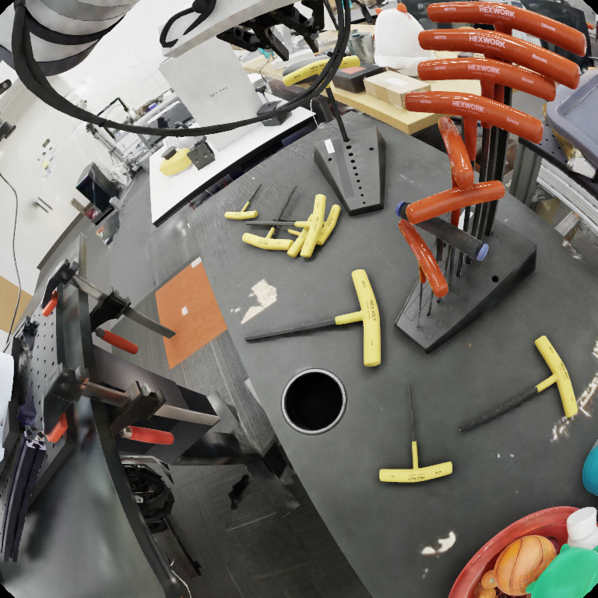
Depth estimate for the black hex key stand near [367, 146], please. Answer in m. Reply in plain English.

Along the camera's viewing axis, the black hex key stand near [367, 146] is 0.459 meters out.

Could you check if the smallest orange-red hex key near [421, 251] is closer to the camera than 0.3 meters?

Yes

How far do you reckon pixel [357, 308] is from the small cardboard box near [389, 81], in m? Reply in plain English.

Taking depth into account, pixel [357, 308] and the small cardboard box near [389, 81] are 0.564 meters apart.

Can you tell if the longest red hex key near [444, 12] is more than 0.07 meters away from the camera?

Yes

With the small cardboard box near [389, 81] as zero, what's the depth of pixel [203, 160], in m? Reply in plain English.

The depth gap between the small cardboard box near [389, 81] and the farther pixel [203, 160] is 0.386 meters.

Quick one: pixel [293, 14] nearer the lens than pixel [580, 286]?

Yes

